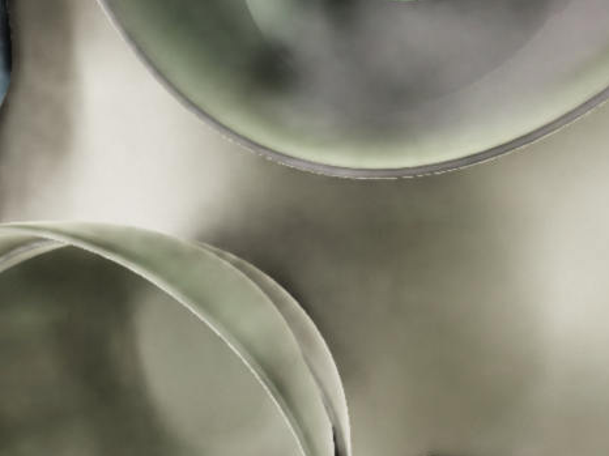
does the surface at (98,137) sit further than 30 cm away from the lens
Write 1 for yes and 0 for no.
0

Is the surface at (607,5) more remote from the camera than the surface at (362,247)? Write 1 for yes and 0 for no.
0

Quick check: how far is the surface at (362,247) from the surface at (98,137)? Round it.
14 cm

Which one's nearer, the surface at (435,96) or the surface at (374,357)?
the surface at (435,96)

